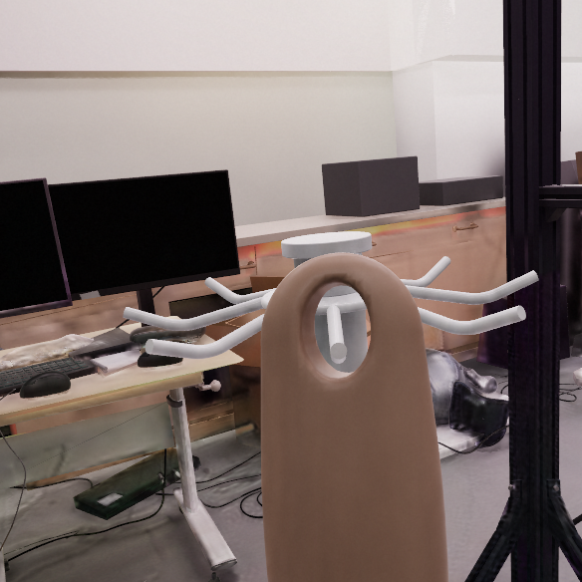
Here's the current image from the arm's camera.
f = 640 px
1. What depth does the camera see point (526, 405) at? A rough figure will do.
1.4 m
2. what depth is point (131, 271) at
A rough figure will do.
1.8 m
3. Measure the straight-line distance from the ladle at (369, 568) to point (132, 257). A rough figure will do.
1.8 m
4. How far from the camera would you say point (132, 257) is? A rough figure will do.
1.8 m
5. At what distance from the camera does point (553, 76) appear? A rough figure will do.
1.3 m
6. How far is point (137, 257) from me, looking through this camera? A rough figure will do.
1.8 m
